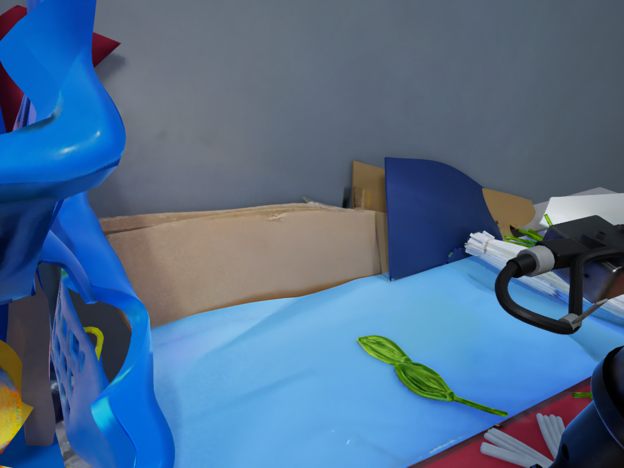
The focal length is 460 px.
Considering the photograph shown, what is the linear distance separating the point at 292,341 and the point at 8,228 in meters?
0.465

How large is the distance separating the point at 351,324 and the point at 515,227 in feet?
1.711

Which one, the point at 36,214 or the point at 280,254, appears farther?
the point at 280,254

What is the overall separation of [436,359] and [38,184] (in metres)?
0.536

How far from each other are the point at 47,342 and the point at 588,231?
40.0 cm

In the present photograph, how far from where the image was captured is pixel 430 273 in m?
0.805

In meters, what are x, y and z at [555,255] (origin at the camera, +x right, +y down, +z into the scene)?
(0.113, 0.010, 0.216)

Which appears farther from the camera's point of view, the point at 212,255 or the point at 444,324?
the point at 444,324

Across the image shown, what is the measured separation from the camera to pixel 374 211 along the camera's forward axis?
795mm

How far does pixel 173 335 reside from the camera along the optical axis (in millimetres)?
602

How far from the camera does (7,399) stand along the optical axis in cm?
38.9

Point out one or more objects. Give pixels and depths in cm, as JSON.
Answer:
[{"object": "green leaf", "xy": [387, 347], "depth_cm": 62.0}, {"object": "navy blue board", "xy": [448, 213], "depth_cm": 85.3}]

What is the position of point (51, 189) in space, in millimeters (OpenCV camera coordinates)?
(-112, -19, 199)

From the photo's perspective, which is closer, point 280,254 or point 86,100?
point 86,100

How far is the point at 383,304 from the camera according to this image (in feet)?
2.345

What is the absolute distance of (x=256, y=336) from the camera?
632 mm

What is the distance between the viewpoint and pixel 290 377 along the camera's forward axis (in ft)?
1.863

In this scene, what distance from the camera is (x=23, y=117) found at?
31.5cm
